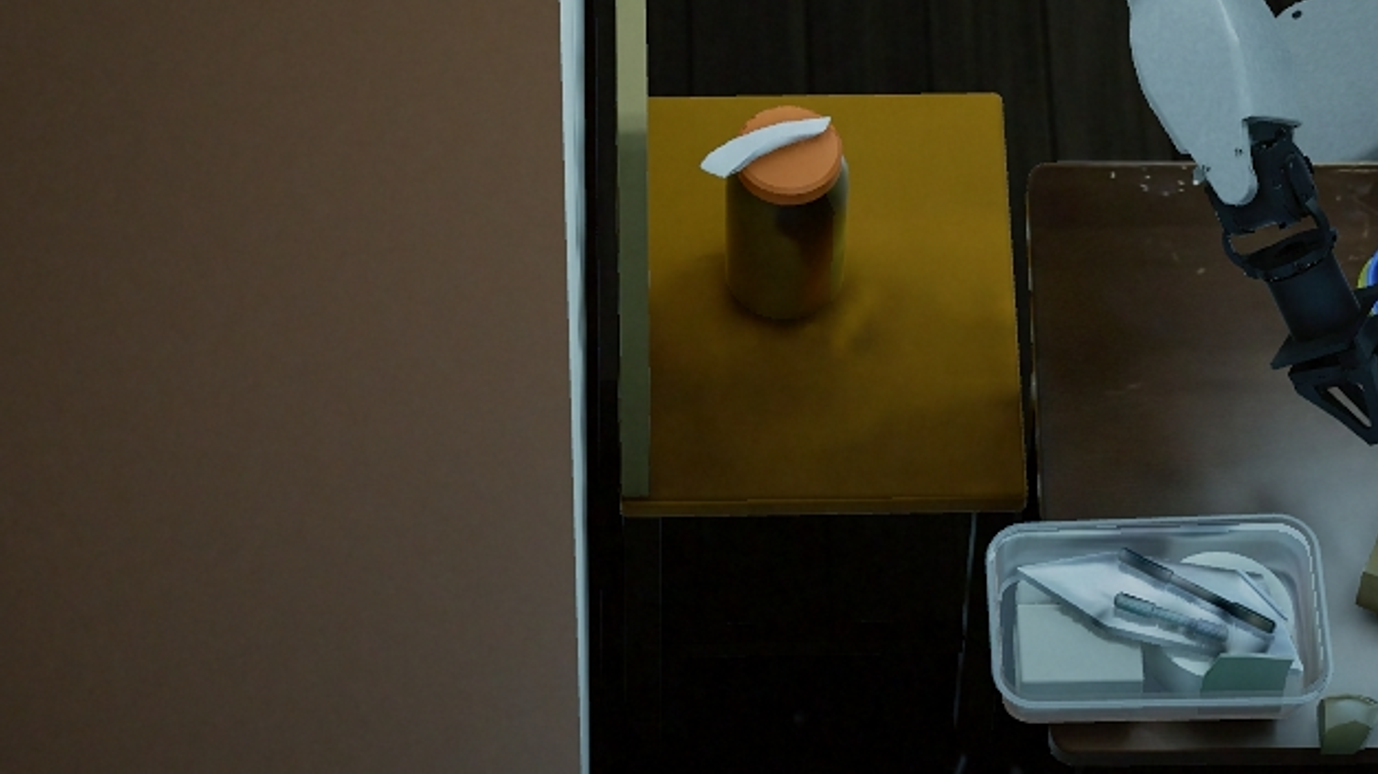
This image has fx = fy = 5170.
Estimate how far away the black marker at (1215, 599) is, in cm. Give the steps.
Physical span ≈ 13.4 cm
Edge pixels: (1118, 552), (1275, 628)
Span in the image = √((1275 - 1118)² + (628 - 552)²) = 174 px
Depth = focal length × physical span / span in the image = 5170 × 13.4 / 174 = 398.1 cm
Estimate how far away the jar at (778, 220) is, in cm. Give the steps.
Physical span ≈ 10.5 cm
Edge pixels: (725, 220), (846, 220)
Span in the image = 846 - 725 = 121 px
Depth = focal length × physical span / span in the image = 5170 × 10.5 / 121 = 448.6 cm
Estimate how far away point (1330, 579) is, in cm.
405.4
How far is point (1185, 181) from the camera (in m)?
4.269
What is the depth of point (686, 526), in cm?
494.7
